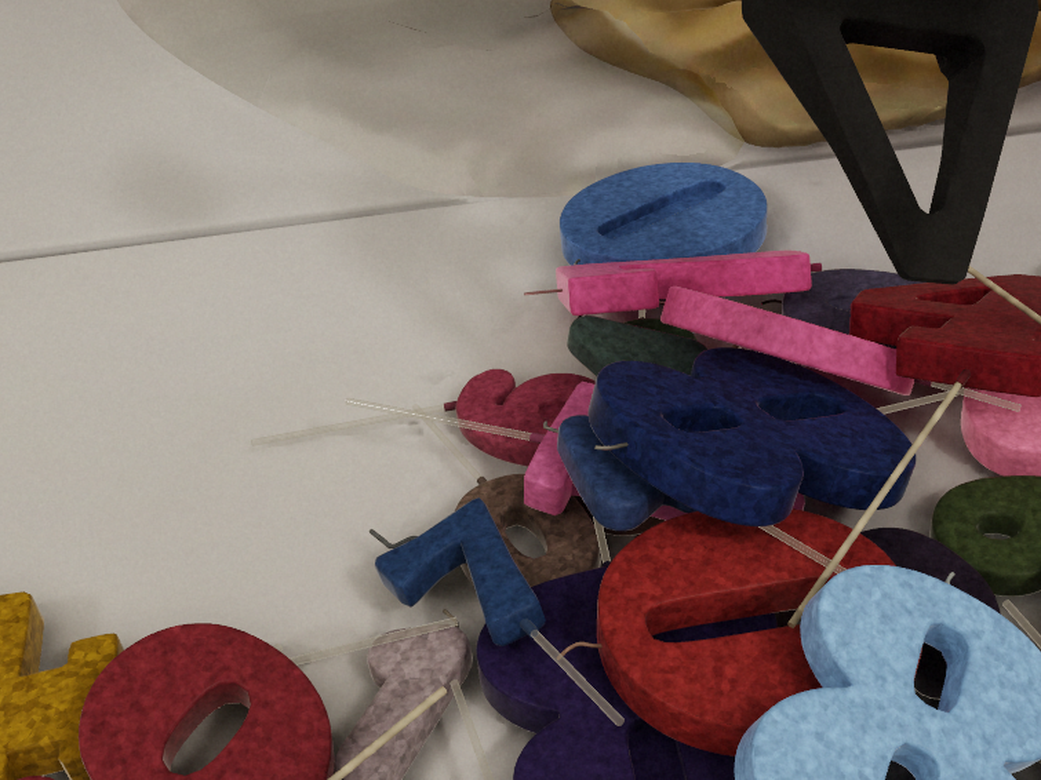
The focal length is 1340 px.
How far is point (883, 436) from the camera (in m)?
0.340
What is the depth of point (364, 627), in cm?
33.5
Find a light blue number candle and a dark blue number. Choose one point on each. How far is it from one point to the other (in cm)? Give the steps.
Light blue number candle: at (885, 624), depth: about 27.6 cm
Dark blue number: at (768, 408), depth: about 34.8 cm
Difference across the image: about 4.5 cm
Depth difference = 34.8 - 27.6 = 7.2 cm
Distance = sqrt(difference across the image^2 + depth difference^2) = sqrt(4.5^2 + 7.2^2) = 8.5 cm
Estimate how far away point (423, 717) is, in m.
0.301
